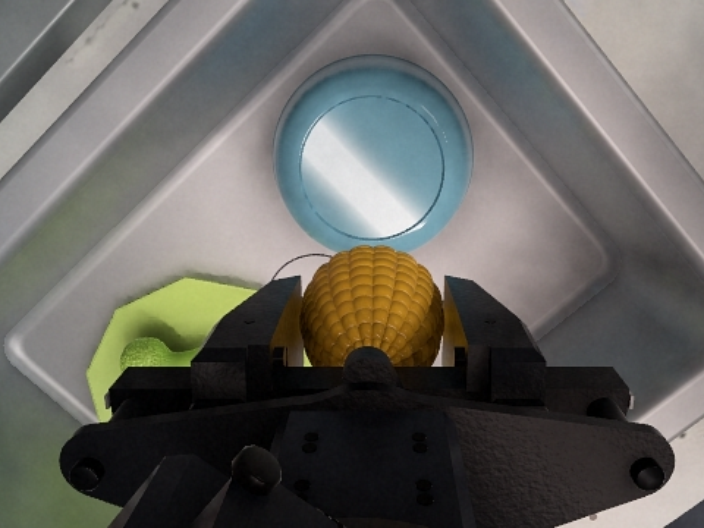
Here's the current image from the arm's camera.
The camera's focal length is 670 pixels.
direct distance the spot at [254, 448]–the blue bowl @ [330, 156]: 17.7 centimetres
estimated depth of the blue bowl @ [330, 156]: 22.5 centimetres
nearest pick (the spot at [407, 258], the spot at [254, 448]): the spot at [254, 448]
